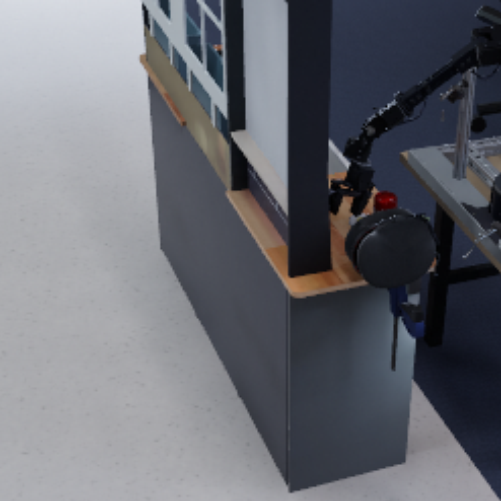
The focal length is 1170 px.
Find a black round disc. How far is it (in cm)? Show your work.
Pixel: (380, 240)
Edges: (345, 249), (438, 249)
Apparent span = 438 - 345 = 93 px
True span: about 16.8 cm
Depth = focal length * true span / apparent span = 1170 * 16.8 / 93 = 211.4 cm
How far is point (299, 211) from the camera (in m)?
2.029
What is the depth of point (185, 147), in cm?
262.0
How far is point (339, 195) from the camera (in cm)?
216.8
